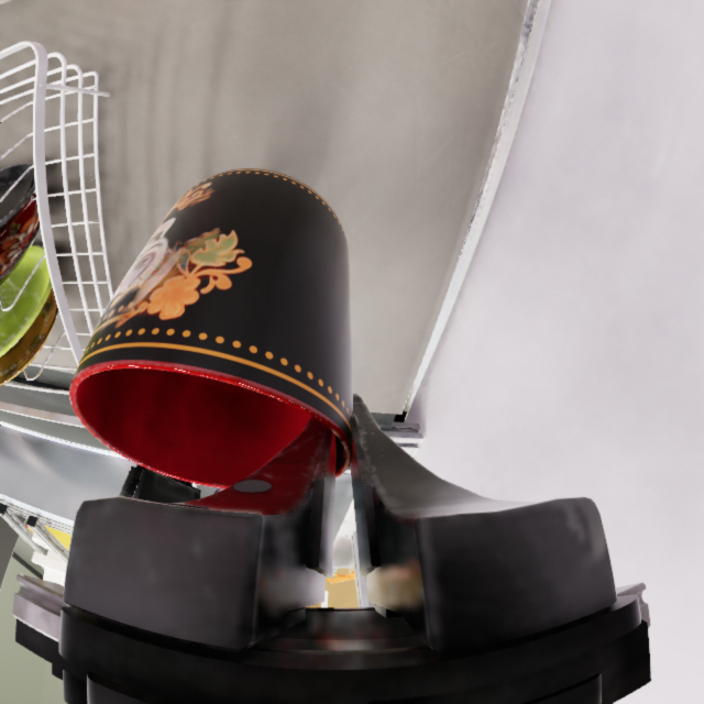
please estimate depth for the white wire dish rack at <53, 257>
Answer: 16.7 cm
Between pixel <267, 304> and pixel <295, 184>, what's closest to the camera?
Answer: Pixel <267, 304>
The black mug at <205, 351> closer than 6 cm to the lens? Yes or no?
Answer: No
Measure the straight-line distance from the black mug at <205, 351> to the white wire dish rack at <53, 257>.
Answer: 19.4 cm
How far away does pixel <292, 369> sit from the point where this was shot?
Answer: 9.0 cm
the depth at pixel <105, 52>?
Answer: 16.7 cm
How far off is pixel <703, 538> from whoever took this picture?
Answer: 9.6 cm
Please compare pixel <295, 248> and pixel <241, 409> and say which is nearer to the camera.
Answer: Pixel <295, 248>
